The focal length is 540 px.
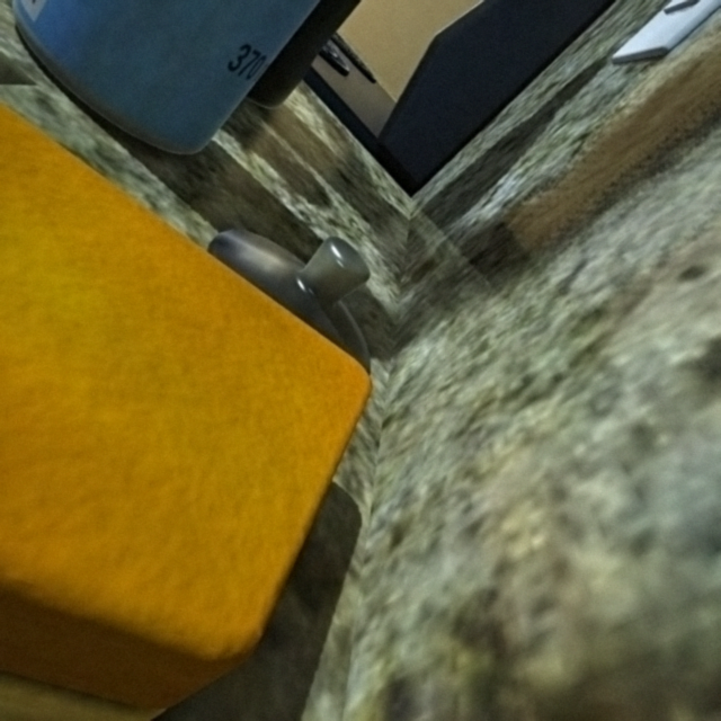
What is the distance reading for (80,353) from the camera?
0.178 feet

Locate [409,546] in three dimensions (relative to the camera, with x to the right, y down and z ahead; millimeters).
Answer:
(9, 36, 103)

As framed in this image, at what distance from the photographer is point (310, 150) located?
12.38 inches

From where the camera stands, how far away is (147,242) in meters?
0.076

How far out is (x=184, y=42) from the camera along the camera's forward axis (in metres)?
0.138

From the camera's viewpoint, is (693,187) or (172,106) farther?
(172,106)

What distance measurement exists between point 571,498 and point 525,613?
0.018 metres

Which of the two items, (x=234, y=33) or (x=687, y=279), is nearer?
(x=687, y=279)

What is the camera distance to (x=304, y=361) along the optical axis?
8.8 cm

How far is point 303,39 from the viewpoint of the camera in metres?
0.268

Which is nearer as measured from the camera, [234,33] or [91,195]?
[91,195]

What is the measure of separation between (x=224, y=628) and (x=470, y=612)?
0.045 meters

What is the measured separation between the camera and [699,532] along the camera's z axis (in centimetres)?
6.2

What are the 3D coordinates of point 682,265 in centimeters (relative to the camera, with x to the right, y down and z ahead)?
(6.1, -1.8, 10.2)

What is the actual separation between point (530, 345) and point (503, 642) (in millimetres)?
70

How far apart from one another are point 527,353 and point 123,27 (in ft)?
0.419

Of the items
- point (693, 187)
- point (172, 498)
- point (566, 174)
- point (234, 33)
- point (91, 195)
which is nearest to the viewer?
point (172, 498)

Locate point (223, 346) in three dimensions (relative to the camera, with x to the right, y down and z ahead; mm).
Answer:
(-19, -2, 74)

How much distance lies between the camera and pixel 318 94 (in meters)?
0.482

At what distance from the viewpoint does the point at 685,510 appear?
0.213 ft

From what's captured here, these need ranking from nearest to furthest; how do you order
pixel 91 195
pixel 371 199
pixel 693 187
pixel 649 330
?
pixel 91 195, pixel 649 330, pixel 693 187, pixel 371 199

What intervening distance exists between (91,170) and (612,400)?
0.088 m

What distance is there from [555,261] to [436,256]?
0.116 metres
